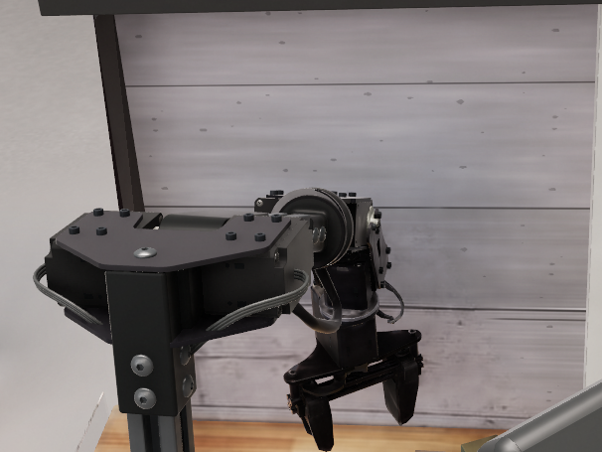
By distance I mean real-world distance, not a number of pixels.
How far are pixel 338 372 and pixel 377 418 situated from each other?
17.5 centimetres

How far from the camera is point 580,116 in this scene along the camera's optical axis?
0.780 metres

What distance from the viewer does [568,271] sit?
848mm

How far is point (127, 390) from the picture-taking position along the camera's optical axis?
46.3 cm

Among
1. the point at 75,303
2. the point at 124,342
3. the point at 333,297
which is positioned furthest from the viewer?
the point at 333,297

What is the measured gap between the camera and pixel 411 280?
87.4 cm

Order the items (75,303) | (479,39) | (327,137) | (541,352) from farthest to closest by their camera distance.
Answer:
(541,352)
(327,137)
(479,39)
(75,303)

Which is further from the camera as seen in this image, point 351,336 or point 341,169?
point 341,169

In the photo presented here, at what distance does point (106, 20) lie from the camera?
778 mm

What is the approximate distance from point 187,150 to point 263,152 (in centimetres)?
5.6

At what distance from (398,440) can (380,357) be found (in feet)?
0.537

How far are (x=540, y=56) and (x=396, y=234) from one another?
17.4 centimetres

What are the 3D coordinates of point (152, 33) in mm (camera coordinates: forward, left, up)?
(798, 101, 131)

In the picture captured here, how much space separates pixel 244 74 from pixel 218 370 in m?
0.265

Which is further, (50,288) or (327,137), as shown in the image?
(327,137)

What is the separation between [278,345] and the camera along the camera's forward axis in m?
0.926

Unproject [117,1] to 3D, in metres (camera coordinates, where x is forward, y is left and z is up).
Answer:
(0.696, 0.108, 0.133)

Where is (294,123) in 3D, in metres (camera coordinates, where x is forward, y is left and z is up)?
(0.818, 0.005, 0.071)

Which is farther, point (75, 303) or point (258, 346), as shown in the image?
point (258, 346)

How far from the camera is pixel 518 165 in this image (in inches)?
31.79

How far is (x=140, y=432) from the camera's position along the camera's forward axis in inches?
18.53

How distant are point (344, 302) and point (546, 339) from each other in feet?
0.655

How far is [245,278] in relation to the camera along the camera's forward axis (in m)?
0.465
